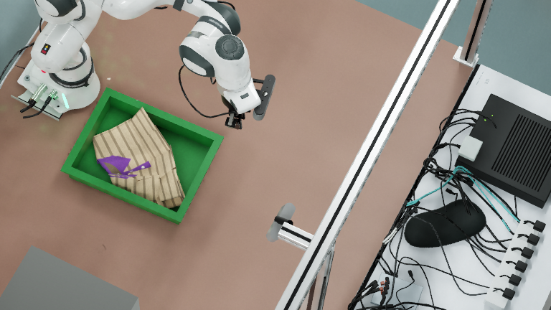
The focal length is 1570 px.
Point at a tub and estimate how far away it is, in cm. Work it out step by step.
Location: (192, 164)
Opposite edges: (83, 129), (202, 181)
Span in pixels = sqrt((202 - 83)**2 + (181 - 129)**2) = 130 px
Physical span ~ 37.3 cm
Distance from the camera = focal length * physical span / span in pixels = 1570 * 37.3 / 130 = 450.5 cm
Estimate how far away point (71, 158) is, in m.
4.414
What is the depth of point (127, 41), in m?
4.651
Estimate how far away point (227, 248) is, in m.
4.396
